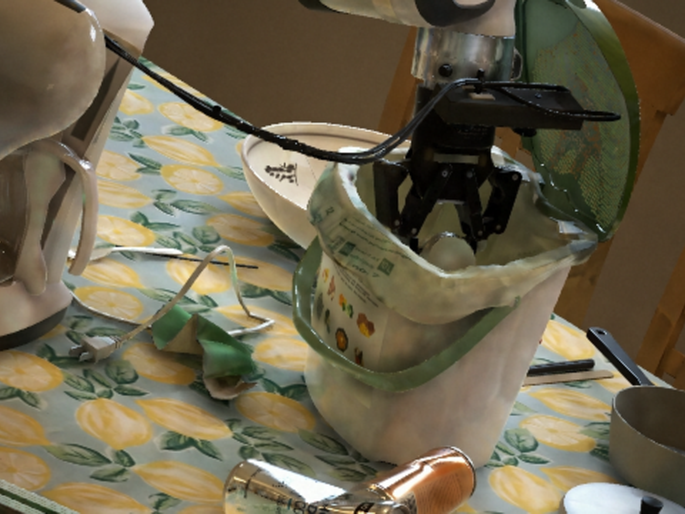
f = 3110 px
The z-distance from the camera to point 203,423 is 2.77 m.
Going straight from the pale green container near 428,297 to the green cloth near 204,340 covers 0.28 m.
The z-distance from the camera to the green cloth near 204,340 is 2.87 m.
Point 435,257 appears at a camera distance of 2.77 m.
